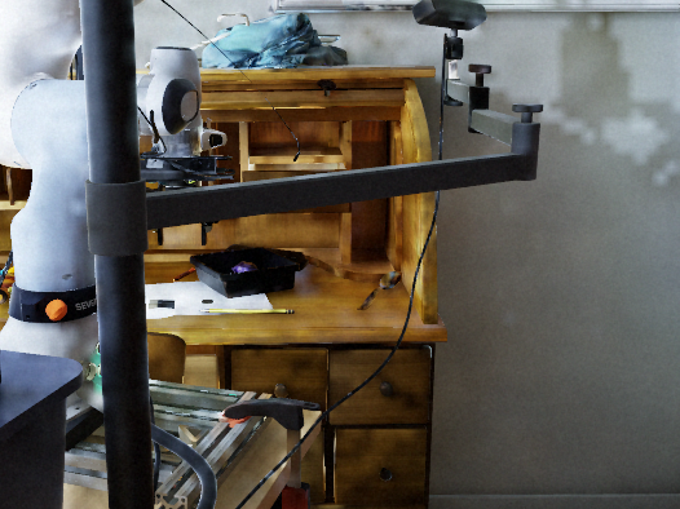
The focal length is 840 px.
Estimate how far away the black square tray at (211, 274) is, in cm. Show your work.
Actual size ~ 21.0 cm
Edges: (199, 278), (299, 265)
Size in the image = sqrt((299 - 199)**2 + (278 - 265)**2) = 101 px
Depth = focal length * actual size / size in the image = 840 * 21.0 / 101 = 174.7 cm
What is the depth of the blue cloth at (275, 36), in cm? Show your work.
Actual size ~ 10.7 cm
Edges: (275, 15), (275, 68)
Size in the image = 68 - 15 = 53 px
Depth = focal length * actual size / size in the image = 840 * 10.7 / 53 = 169.6 cm
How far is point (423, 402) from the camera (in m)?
1.49
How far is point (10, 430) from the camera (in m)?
0.62
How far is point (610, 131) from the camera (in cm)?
194.5
